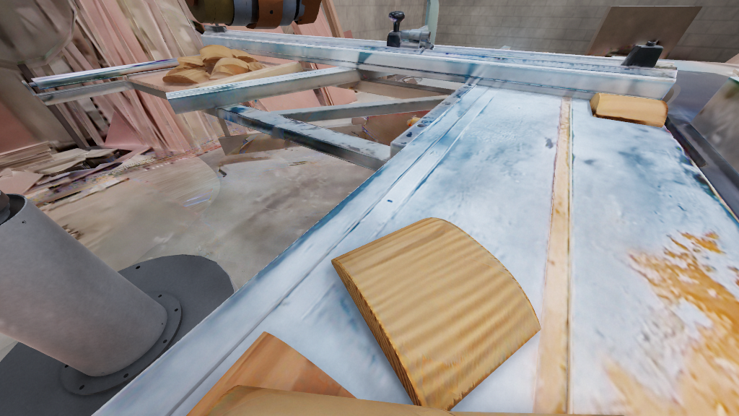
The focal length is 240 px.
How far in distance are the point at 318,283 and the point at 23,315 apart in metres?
0.613

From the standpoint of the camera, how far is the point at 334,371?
147 mm

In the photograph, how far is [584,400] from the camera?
0.137m

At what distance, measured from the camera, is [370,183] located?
0.303 m

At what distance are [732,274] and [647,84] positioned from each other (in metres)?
0.514

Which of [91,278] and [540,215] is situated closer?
[540,215]

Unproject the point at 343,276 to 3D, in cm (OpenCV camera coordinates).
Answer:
(-2.0, 5.3, 18.3)

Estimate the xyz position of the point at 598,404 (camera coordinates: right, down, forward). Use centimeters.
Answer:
(13.0, 11.1, 13.5)

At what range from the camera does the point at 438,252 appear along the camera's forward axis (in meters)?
0.179

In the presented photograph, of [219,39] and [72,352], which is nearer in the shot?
[72,352]

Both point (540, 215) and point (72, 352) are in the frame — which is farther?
point (72, 352)

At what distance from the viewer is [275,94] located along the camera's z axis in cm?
72.8

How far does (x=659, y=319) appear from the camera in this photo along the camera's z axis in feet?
0.563

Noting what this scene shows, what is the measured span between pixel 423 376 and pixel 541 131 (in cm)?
46.8

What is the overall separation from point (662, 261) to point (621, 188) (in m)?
0.119

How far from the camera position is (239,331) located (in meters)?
0.165

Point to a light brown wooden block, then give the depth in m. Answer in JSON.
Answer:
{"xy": [460, 313], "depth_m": 0.148}

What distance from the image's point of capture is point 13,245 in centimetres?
37.9
